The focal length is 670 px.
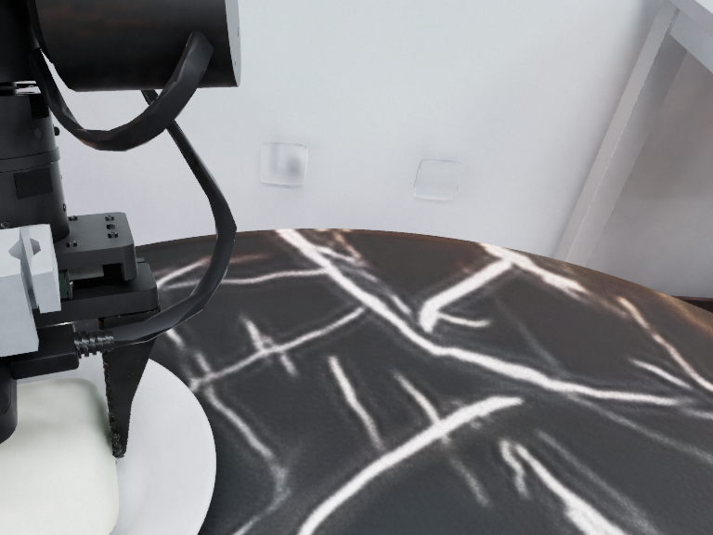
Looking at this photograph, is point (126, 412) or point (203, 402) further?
point (203, 402)

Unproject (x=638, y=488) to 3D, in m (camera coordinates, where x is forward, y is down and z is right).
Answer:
(0.345, 0.113, 0.145)

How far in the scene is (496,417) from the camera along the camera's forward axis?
36.7 centimetres

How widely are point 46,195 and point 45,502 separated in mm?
118

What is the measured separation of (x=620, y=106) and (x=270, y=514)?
108.3 cm

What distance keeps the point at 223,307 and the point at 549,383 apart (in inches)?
7.78

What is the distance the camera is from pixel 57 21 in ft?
0.687

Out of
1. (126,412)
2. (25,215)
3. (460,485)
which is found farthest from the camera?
(460,485)

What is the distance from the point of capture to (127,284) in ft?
0.833

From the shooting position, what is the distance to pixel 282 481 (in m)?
0.319

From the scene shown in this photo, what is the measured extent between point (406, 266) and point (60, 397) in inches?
9.48

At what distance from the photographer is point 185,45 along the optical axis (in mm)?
218

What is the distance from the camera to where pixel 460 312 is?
429mm

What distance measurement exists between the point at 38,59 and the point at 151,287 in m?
0.089

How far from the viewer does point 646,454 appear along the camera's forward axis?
1.188ft

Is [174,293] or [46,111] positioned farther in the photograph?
[174,293]

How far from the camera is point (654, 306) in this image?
462mm

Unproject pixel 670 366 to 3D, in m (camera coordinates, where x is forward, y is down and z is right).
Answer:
(0.418, 0.062, 0.196)

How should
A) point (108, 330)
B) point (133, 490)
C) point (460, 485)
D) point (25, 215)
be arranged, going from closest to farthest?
point (108, 330), point (25, 215), point (133, 490), point (460, 485)

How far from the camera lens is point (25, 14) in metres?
0.230

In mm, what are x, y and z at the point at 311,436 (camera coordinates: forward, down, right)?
(341, 86, -23)

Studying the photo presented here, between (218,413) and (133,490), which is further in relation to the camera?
(218,413)

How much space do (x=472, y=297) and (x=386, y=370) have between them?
0.302ft
